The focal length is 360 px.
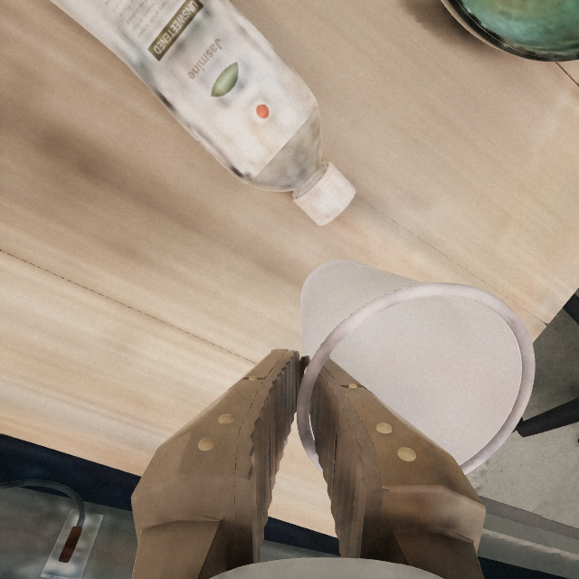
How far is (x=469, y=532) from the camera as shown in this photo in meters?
0.083

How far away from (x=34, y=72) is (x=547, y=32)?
1.052ft

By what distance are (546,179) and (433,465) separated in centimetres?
29.7

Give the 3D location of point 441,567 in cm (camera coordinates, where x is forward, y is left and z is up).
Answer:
(7.5, -3.1, -5.8)

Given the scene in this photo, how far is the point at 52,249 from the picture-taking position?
249 mm

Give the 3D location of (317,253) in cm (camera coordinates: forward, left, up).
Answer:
(28.0, -2.2, 2.8)

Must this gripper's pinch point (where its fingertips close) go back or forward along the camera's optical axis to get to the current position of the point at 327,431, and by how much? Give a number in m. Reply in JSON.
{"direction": "back", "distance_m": 0.042}

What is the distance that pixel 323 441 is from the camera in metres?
0.139

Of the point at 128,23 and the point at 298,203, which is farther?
the point at 298,203

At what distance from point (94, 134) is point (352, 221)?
18.4cm

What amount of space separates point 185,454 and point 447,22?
0.297 metres

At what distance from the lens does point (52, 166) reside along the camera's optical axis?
233mm

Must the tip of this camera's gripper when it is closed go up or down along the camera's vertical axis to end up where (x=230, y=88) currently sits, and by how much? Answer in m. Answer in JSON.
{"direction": "up", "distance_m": 0.140}

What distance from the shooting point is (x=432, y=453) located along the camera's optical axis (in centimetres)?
9.1

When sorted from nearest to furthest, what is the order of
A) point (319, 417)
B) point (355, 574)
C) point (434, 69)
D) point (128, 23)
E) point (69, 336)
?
point (355, 574) < point (319, 417) < point (128, 23) < point (434, 69) < point (69, 336)

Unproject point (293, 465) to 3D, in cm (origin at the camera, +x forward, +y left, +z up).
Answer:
(34.6, -0.4, -16.8)

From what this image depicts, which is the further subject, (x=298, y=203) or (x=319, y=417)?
(x=298, y=203)

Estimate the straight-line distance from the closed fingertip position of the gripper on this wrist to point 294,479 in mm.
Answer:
230

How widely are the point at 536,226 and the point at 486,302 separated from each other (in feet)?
0.716

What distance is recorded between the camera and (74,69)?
0.716 ft

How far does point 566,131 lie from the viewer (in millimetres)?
280

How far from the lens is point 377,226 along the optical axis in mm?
281

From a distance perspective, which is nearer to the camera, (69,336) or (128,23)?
(128,23)

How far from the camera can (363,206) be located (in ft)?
0.899

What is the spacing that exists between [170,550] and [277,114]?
185 millimetres

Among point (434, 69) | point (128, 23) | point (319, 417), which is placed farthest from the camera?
point (434, 69)

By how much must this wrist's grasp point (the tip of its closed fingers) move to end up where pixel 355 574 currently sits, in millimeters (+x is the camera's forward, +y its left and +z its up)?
(-111, -4, -10)
